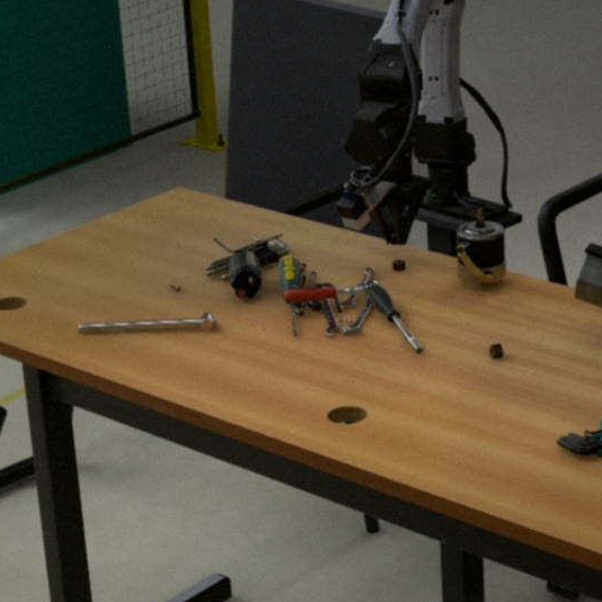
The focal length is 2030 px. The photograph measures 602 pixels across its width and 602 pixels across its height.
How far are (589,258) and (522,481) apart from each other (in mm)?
420

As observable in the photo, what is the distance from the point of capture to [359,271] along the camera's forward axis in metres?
2.994

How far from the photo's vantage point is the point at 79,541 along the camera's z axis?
3302 mm

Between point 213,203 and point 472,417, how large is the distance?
92.0 centimetres

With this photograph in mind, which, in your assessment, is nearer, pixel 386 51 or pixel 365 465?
pixel 365 465

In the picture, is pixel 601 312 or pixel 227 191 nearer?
pixel 601 312

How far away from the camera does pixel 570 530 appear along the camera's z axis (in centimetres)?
224.0

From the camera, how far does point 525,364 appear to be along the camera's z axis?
2652 mm

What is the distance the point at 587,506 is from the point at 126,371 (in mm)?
711

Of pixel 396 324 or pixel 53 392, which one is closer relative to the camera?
pixel 396 324

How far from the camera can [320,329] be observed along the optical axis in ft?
9.186

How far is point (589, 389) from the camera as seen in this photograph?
257.1cm

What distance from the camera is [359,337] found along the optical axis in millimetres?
2767

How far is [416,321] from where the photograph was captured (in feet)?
9.203

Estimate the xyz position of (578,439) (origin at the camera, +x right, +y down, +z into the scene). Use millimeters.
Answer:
(333, 165, 2427)

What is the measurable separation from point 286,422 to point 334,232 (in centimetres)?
66.8

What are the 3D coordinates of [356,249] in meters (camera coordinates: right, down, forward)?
(0.085, -0.078, 3.075)
